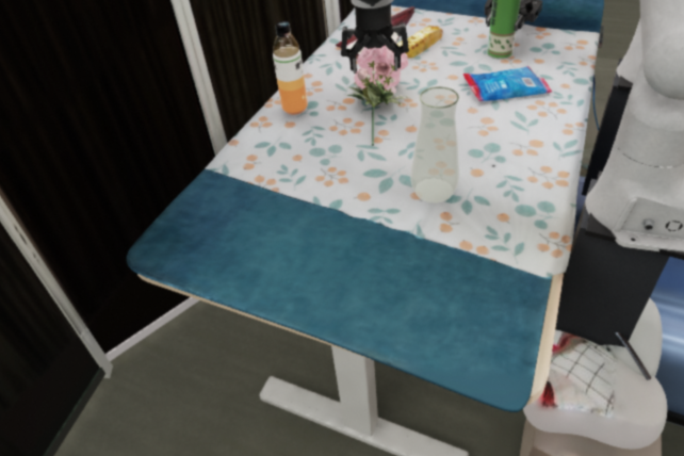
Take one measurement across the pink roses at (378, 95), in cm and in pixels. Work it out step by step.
Physical span ≈ 12.6 cm
Opposite edges: (350, 87), (400, 102)
Apparent span = √((400 - 350)² + (102 - 87)²) = 52 px
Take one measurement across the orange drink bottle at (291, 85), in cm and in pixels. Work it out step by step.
Physical span ≈ 18.5 cm
Opposite edges: (284, 37), (296, 114)
Apparent span = √((296 - 284)² + (114 - 37)²) = 78 px
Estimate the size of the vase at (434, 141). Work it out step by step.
Physical span ≈ 21.0 cm
Opposite edges: (434, 87), (434, 202)
Apparent span = 202 - 87 = 115 px
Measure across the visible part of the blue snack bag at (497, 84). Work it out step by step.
Physical span ≈ 17.8 cm
Opposite edges: (471, 88), (544, 79)
Apparent span = √((544 - 471)² + (88 - 79)²) = 74 px
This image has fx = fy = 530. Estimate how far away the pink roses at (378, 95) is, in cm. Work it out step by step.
Distance = focal length × physical span / apparent span = 530 × 12.6 / 52 = 128.4 cm
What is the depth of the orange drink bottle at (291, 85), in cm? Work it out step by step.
Distance = focal length × physical span / apparent span = 530 × 18.5 / 78 = 125.7 cm
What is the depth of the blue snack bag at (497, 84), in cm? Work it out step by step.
Distance = focal length × physical span / apparent span = 530 × 17.8 / 74 = 127.5 cm
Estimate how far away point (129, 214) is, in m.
1.45
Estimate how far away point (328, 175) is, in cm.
108.7
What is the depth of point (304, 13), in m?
2.01
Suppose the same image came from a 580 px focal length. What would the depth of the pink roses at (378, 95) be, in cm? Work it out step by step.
Distance = focal length × physical span / apparent span = 580 × 12.6 / 52 = 140.5 cm
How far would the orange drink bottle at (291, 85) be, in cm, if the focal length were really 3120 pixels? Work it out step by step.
Distance = focal length × physical span / apparent span = 3120 × 18.5 / 78 = 740.0 cm
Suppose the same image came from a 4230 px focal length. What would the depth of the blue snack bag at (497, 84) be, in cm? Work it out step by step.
Distance = focal length × physical span / apparent span = 4230 × 17.8 / 74 = 1017.5 cm
